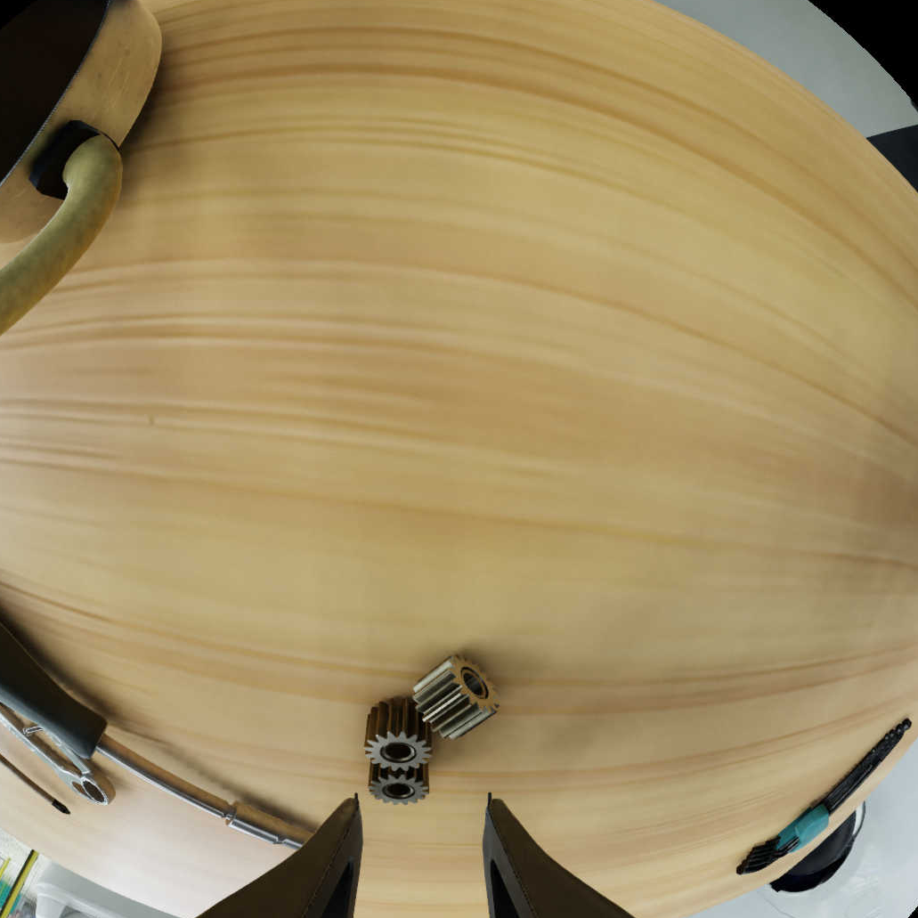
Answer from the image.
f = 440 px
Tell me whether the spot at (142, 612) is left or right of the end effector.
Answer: left
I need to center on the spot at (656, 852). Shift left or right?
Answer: right
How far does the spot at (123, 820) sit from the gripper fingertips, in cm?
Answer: 19 centimetres
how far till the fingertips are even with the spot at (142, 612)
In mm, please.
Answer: 6 millimetres
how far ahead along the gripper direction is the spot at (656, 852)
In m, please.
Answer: 0.05 metres
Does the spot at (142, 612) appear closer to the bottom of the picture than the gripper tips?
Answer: no
